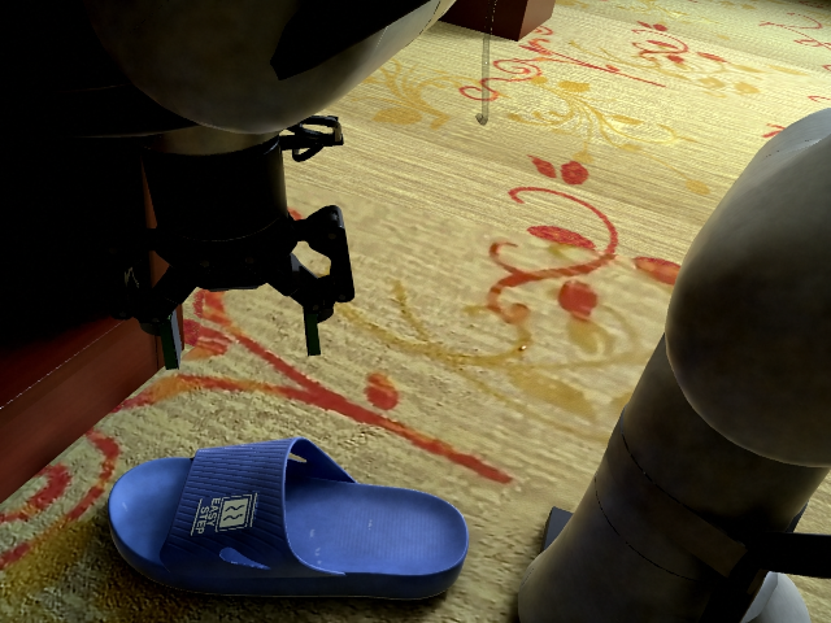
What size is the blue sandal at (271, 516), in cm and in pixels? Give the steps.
Real size ≈ 27.8 cm
Edges: (107, 513), (464, 521)
Apparent size = √((464 − 107)² + (521 − 513)²) = 357 px
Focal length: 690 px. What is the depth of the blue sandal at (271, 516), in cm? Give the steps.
Distance = focal length × real size / apparent size = 690 × 27.8 / 357 = 53.7 cm
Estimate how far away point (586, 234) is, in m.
1.070
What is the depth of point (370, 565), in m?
0.517
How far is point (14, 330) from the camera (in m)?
0.574
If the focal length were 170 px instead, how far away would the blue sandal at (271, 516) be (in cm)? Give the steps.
Distance = focal length × real size / apparent size = 170 × 27.8 / 357 = 13.2 cm
